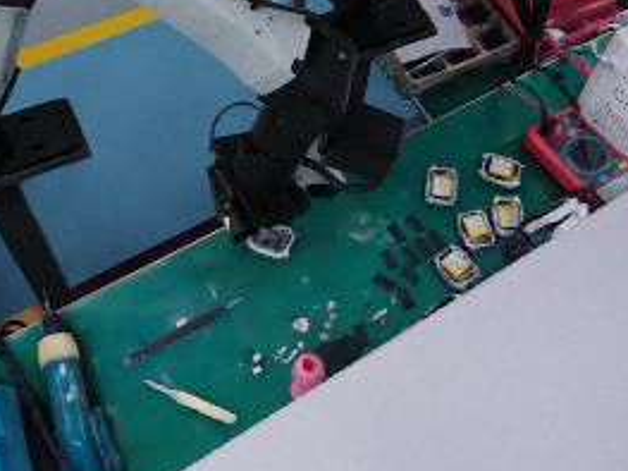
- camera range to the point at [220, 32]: 61.0 cm
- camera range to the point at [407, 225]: 92.4 cm
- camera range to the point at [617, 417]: 40.6 cm
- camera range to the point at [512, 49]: 131.1 cm
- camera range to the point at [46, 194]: 175.2 cm
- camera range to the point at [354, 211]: 92.8 cm
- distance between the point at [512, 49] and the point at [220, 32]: 82.5 cm
